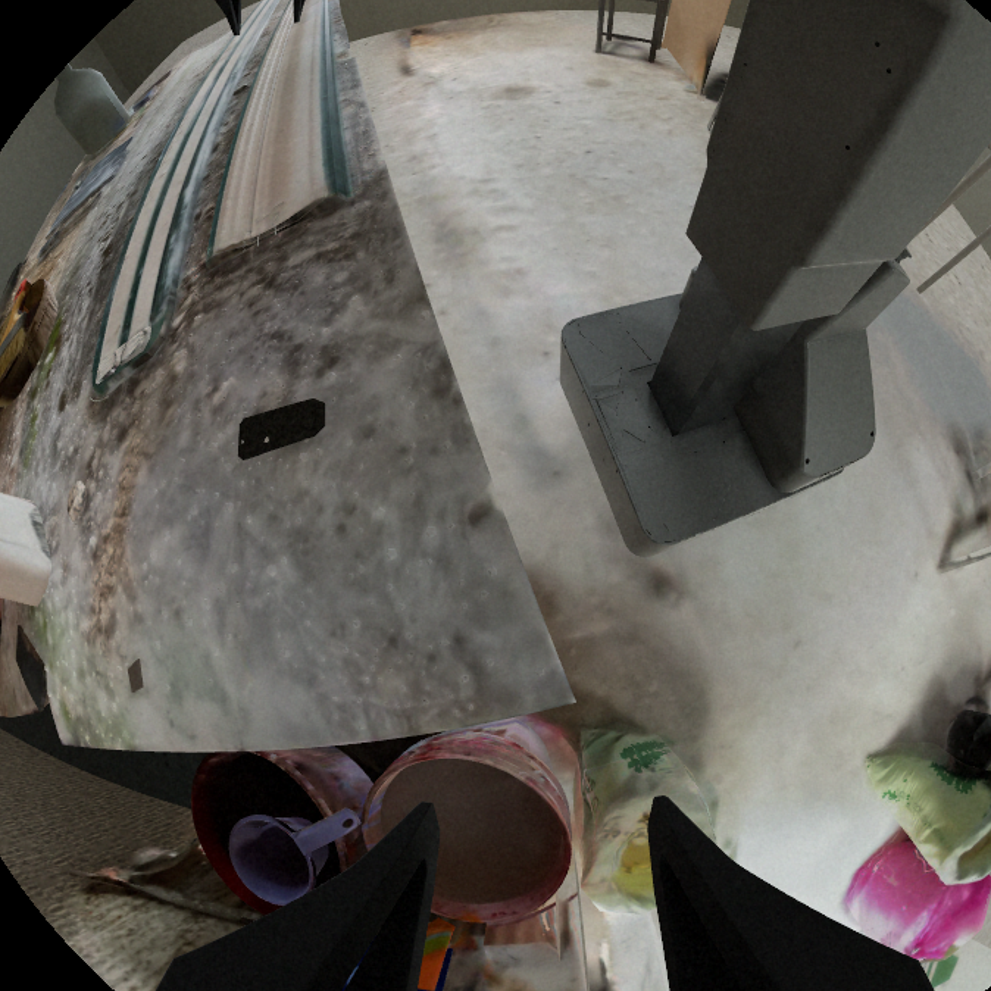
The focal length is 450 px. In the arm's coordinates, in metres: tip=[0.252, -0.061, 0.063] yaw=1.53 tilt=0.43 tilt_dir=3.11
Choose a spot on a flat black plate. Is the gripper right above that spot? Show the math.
Flat black plate: at (297, 430)
Where the gripper would land: (547, 708)
Error right in the image: about -0.161 m
Error up in the image: about 0.158 m
Image right, in the arm's axes = (cos(yaw), sin(yaw)) = (cos(1.53), sin(1.53)) = (0.041, 0.999)
Image up, in the arm's axes = (-sin(yaw), cos(yaw)) = (-0.999, 0.041)
Move = error right * image right + error up * image up = -0.161 * (0.041, 0.999) + 0.158 * (-0.999, 0.041) = (-0.164, -0.154) m
Target = tip + move = (0.252, -0.061) + (-0.164, -0.154) = (0.088, -0.215) m
Distance to move = sqrt((-0.164)^2 + (-0.154)^2) = 0.225 m
Lined up (within 0.02 m)? 0.225 >= 0.02, so no
